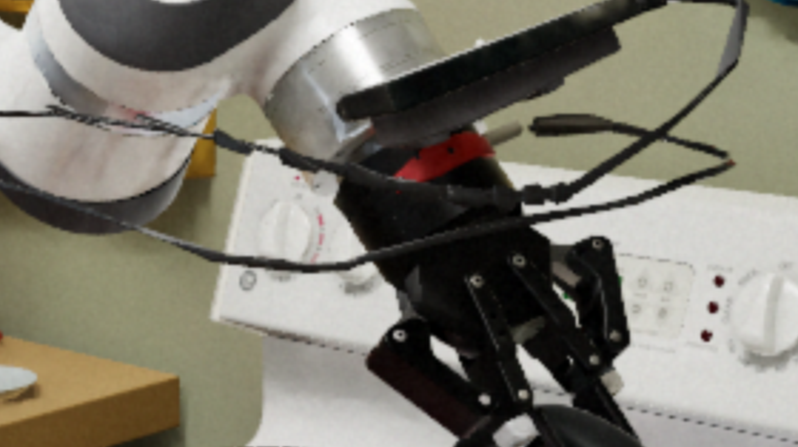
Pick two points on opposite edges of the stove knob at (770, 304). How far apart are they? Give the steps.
Physical size: about 5.1 cm
Edges: (770, 273), (770, 355)
Apparent size = 355 - 273 = 82 px
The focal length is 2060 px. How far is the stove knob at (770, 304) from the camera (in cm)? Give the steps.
Depth = focal length * physical size / apparent size = 2060 * 5.1 / 82 = 128.1 cm
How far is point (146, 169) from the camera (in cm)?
97.3
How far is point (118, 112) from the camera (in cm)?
92.7
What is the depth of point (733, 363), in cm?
131.2
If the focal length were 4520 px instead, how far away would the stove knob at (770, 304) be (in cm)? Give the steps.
Depth = focal length * physical size / apparent size = 4520 * 5.1 / 82 = 281.1 cm
